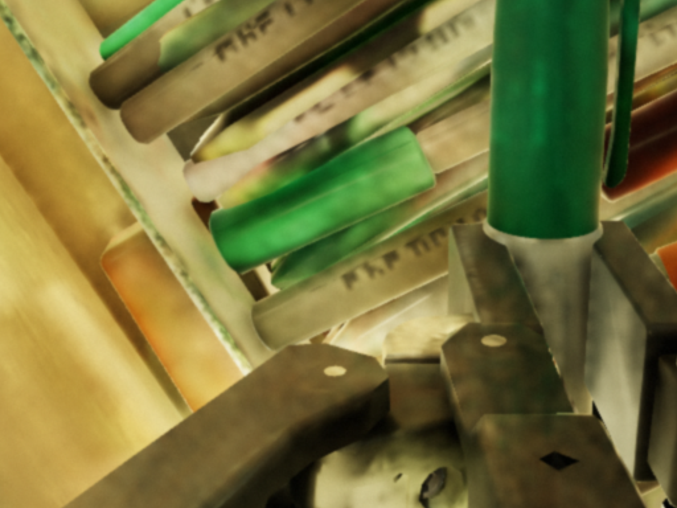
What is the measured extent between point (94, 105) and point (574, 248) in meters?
0.135

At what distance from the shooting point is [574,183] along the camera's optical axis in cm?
15.3

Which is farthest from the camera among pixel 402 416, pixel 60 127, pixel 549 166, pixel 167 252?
pixel 60 127

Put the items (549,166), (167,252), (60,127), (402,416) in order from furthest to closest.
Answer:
(60,127), (167,252), (549,166), (402,416)

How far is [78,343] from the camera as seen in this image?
278 mm

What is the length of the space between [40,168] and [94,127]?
0.187 ft

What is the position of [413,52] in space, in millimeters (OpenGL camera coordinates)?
(17, 46, -254)

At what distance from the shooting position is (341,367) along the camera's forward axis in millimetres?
120

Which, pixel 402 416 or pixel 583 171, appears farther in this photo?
pixel 583 171

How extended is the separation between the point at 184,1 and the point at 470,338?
151mm

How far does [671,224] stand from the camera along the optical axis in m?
0.273

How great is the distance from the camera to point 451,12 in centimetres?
25.3

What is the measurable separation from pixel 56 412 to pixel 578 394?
0.416 feet

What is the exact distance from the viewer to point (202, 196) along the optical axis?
0.871 ft

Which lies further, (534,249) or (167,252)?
(167,252)

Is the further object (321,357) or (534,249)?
(534,249)

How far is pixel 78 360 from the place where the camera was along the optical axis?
0.272 m

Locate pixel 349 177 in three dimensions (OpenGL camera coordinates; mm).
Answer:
(3, 18, -262)

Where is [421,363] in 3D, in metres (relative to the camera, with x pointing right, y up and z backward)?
(0.010, -0.013, -0.134)

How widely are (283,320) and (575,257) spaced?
12.5 cm

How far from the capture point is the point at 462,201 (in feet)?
0.868

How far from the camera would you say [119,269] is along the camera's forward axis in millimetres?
286

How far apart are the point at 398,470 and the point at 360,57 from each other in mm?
150
